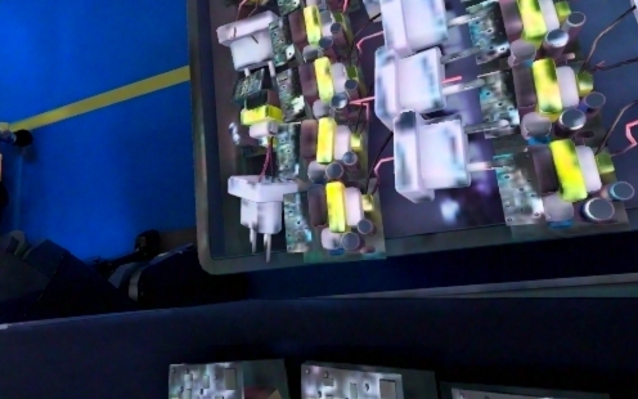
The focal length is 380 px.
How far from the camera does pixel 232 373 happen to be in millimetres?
128

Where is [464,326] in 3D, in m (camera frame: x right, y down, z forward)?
(0.047, 0.040, 0.135)

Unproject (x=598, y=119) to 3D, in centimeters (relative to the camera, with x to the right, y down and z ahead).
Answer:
(12.9, -3.9, 18.6)

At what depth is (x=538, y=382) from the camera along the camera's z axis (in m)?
0.13

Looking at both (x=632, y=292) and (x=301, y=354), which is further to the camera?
(x=301, y=354)

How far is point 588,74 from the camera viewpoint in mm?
181

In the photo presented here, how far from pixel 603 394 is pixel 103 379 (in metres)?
0.19

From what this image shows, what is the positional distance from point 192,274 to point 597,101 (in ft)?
2.29

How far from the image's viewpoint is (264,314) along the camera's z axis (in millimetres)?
154

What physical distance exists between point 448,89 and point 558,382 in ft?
0.40

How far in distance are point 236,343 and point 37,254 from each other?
15.78 inches

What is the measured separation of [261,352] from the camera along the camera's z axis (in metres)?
0.15

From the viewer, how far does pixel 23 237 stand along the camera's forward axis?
0.42 metres

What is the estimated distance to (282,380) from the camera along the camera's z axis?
144 mm

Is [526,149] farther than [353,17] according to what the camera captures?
No

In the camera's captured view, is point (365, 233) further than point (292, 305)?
Yes

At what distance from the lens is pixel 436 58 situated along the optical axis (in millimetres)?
187

